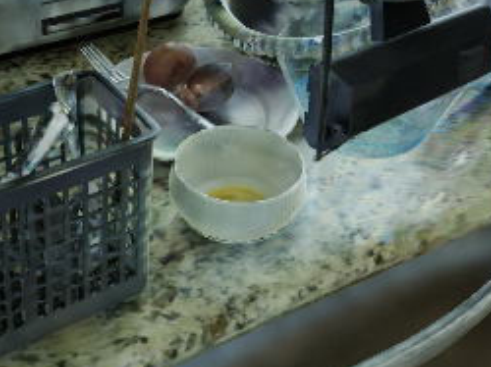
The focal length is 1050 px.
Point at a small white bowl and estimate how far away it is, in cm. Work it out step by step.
Position in the image: (252, 189)
Edge pixels: (168, 184), (305, 184)
Size in the image = 305 - 168 = 137 px
True size: about 10.6 cm
Depth = focal length * true size / size in the image = 1050 * 10.6 / 137 = 81.2 cm
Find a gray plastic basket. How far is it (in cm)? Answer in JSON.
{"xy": [59, 267], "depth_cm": 74.0}
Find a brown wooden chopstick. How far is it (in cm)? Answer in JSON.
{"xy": [136, 75], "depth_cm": 67.3}
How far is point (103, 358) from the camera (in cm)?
71.7
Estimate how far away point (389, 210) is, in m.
0.883
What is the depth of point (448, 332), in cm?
91.9
